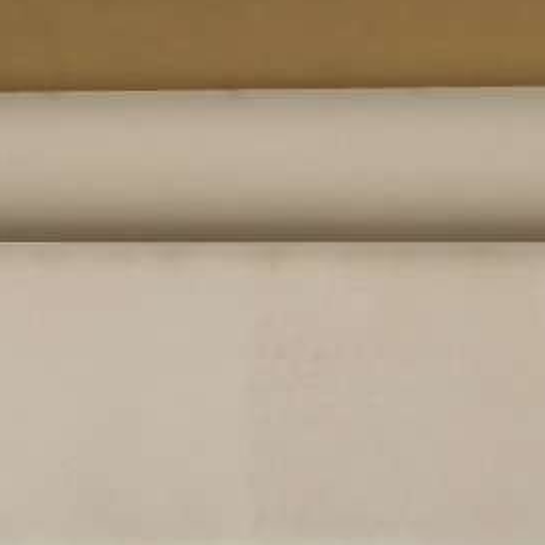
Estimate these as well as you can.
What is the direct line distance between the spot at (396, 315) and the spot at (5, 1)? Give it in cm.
4.0

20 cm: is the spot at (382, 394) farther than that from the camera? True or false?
false

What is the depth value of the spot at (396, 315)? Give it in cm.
9.8

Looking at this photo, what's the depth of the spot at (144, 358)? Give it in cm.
9.6

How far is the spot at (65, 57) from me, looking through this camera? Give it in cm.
11.3

